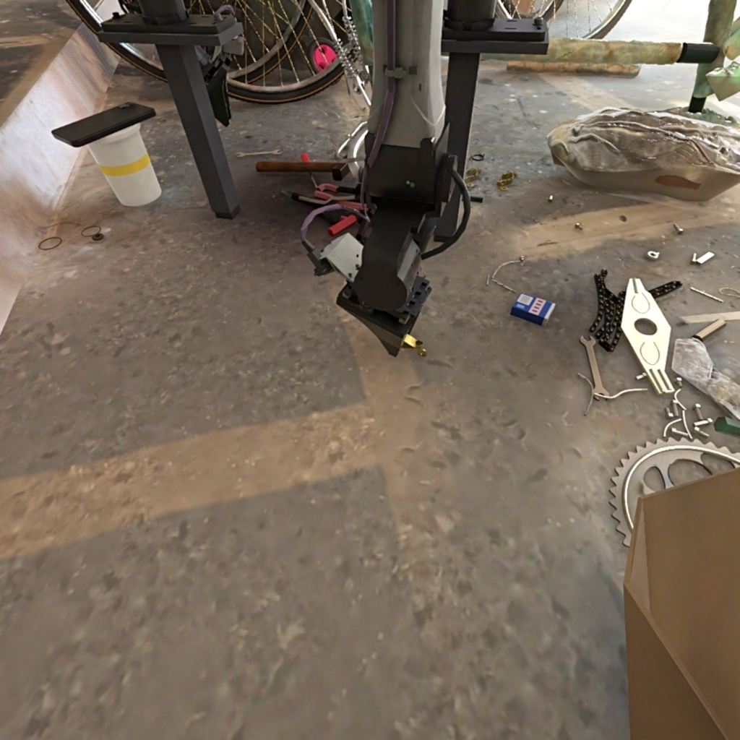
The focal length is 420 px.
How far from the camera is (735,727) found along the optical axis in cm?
33.3

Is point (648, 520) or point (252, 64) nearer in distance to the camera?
point (648, 520)

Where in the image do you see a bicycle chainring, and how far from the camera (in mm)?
[676, 452], 509 mm

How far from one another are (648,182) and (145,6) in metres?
0.946

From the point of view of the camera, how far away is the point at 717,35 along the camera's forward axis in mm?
748

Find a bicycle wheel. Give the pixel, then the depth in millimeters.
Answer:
[272,95], 1279 millimeters

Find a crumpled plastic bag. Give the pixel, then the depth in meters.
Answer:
(697, 371), 0.576 meters

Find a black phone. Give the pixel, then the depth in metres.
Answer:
(89, 133), 0.800 metres

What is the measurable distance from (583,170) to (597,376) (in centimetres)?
53.3

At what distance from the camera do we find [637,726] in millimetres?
282

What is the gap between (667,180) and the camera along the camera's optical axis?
847mm

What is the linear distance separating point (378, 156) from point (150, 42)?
52.5 cm

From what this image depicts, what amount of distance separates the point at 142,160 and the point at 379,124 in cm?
75.0

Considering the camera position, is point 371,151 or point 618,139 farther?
point 618,139

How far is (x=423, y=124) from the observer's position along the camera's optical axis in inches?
14.05

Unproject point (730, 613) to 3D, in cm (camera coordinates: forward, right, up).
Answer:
(33.1, 28.1, -19.0)

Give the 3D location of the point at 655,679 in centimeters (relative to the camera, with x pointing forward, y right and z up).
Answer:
(26.6, 17.9, -19.4)

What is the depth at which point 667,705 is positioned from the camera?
0.260 metres

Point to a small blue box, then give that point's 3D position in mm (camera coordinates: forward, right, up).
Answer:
[527,305], at (662, 247, 101)

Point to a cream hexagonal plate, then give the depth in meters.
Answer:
(642, 308), 0.656 meters

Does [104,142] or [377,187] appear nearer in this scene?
[377,187]

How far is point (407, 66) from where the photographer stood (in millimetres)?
327

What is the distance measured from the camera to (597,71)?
1345mm
